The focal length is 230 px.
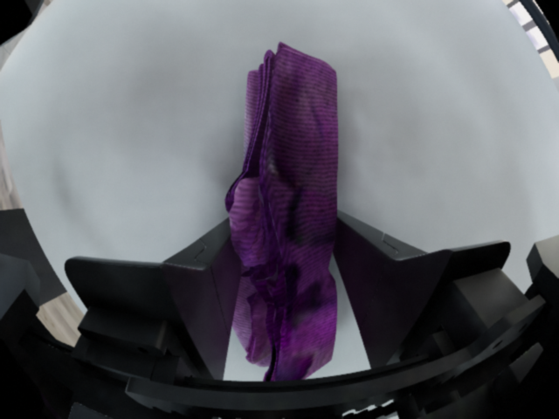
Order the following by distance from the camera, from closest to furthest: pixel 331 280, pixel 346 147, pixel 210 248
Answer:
pixel 210 248 < pixel 331 280 < pixel 346 147

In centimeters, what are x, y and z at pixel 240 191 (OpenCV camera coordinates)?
(-1.3, -0.6, 7.9)

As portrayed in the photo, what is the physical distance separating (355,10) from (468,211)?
16.3 cm

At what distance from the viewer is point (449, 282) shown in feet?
0.14

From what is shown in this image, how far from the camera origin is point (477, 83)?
0.399 ft

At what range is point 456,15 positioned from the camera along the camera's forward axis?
0.12m

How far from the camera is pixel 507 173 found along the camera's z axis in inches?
5.03

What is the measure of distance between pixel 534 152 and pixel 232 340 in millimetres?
321

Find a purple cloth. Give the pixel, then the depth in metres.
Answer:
(296, 280), 0.080 metres

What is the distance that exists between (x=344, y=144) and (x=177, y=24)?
138 mm

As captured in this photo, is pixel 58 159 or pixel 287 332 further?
pixel 58 159

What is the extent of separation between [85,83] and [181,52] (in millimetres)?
82

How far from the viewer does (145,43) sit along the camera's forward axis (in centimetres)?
11.1

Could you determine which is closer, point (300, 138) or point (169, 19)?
point (300, 138)

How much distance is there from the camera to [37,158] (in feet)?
0.37

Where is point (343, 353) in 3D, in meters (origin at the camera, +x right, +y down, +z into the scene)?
(0.043, 0.096, 0.130)

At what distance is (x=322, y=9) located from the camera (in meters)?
0.11

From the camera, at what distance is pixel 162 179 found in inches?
4.67
